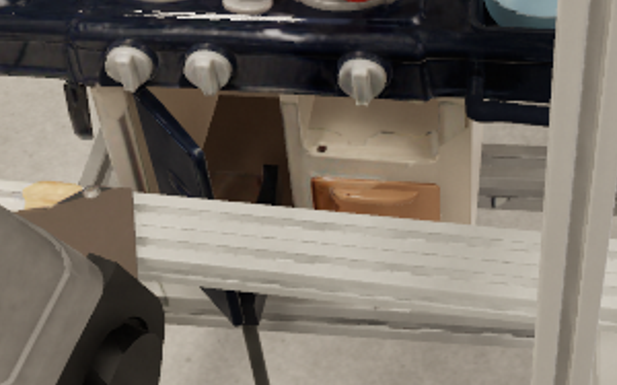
Operator: Straight-line distance, the surface at 52,21 to the dark blue oven door located at 165,145?
Robot: As the crow flies, the surface at 52,21 to the dark blue oven door located at 165,145 is 9.6 cm.
Operator: How far does the camera sit from the dark blue oven door located at 165,145?
Robot: In this image, the depth of the dark blue oven door located at 165,145 is roughly 72.4 cm.
Operator: For this image, determine the depth of the surface at 105,316.
Robot: Looking through the camera, the surface at 105,316 is about 42.8 cm away.
Operator: Taking 100 cm as the threshold, is the knob located at 363,81 beyond it from the camera? (Y/N)
Robot: N
